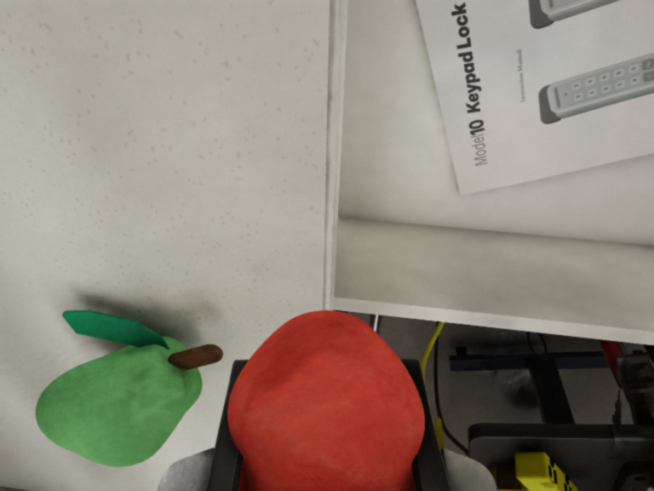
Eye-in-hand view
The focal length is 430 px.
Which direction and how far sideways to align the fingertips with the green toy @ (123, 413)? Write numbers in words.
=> Left by ninety-two millimetres
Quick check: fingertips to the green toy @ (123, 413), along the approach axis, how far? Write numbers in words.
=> Twenty-nine millimetres
